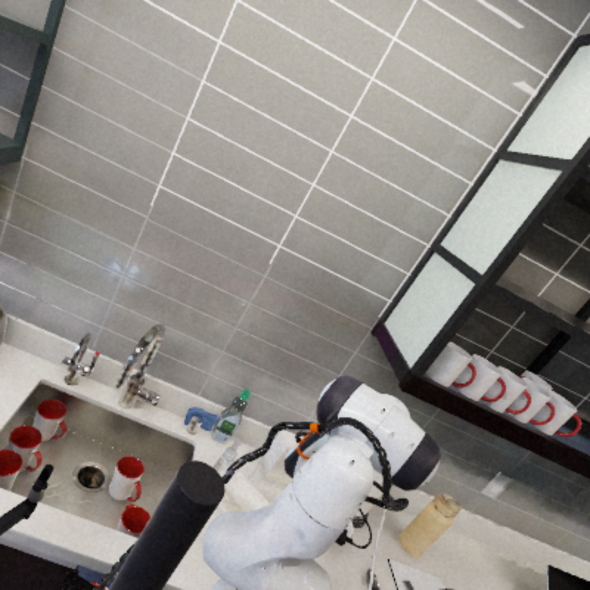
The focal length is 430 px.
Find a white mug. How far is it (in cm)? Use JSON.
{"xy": [512, 391], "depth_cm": 114.5}
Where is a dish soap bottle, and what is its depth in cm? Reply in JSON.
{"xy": [227, 425], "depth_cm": 149.9}
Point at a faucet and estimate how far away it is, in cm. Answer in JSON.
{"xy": [127, 368], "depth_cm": 118.5}
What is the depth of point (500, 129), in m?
1.179
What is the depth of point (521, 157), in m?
1.079
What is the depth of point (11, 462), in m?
1.212
